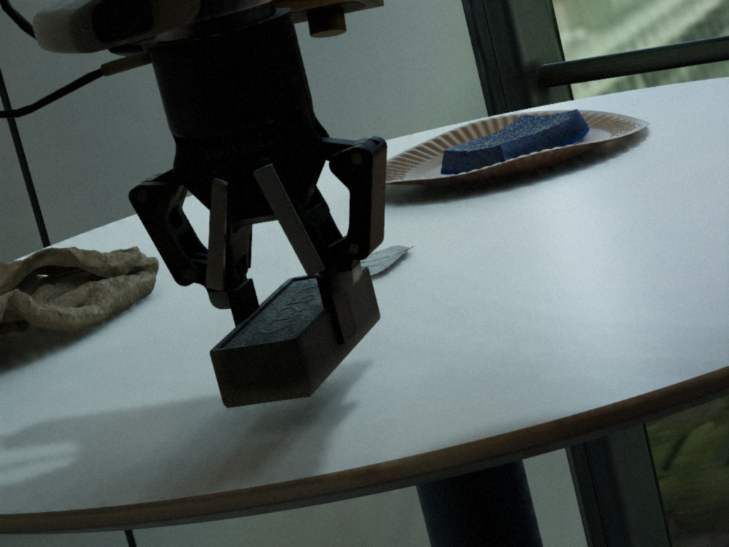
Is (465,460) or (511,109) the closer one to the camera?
(465,460)

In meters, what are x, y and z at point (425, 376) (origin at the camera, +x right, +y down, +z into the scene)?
(0.032, 0.054, 1.056)

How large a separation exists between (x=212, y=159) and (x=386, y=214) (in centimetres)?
47.6

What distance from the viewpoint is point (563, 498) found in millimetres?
2975

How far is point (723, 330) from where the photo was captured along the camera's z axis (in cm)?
100.5

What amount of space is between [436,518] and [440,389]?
386 mm

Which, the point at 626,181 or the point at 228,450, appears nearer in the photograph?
the point at 228,450

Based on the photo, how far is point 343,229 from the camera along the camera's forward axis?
1479 mm

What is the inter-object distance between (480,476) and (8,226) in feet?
2.628

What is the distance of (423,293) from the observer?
123.1cm

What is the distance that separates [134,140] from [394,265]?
3.027 feet

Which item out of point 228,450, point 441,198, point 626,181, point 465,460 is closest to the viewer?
point 465,460

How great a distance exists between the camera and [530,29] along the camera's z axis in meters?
2.996

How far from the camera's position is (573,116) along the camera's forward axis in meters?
1.575

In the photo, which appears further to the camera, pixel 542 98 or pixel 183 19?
pixel 542 98

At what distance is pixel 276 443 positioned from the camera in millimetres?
1005

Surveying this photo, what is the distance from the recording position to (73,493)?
1.007 meters

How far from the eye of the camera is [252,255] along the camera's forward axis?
1.469 meters

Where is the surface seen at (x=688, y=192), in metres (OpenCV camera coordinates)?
(0.215, -0.054, 1.320)

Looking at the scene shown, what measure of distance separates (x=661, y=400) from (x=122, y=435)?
311 mm

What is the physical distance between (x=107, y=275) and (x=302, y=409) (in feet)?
1.253

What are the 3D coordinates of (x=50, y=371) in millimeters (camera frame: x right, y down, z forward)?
(-200, 62, 1272)

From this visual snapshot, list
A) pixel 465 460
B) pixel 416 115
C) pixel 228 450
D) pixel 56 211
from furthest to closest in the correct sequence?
pixel 416 115, pixel 56 211, pixel 228 450, pixel 465 460
